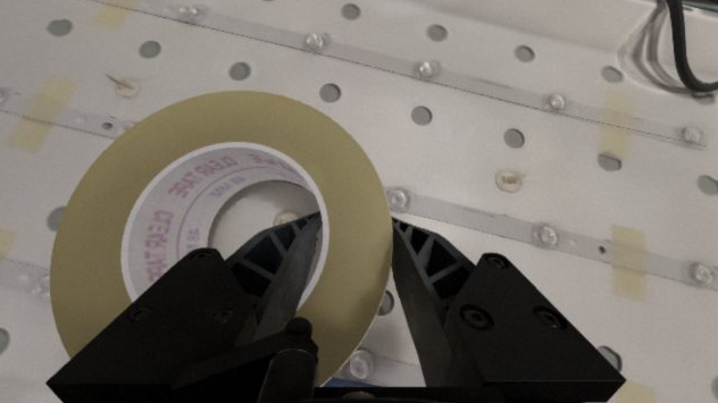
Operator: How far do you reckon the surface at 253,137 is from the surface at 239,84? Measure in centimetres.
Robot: It comes to 11.4 centimetres.
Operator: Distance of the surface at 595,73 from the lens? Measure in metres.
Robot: 0.188 metres from the camera.
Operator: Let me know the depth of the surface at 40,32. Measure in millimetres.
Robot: It's 181 millimetres away.
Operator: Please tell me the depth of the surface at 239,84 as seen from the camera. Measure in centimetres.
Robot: Around 17.8 centimetres.
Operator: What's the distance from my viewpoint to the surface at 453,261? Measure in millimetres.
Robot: Around 73 millimetres.
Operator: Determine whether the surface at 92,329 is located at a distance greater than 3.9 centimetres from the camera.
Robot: Yep
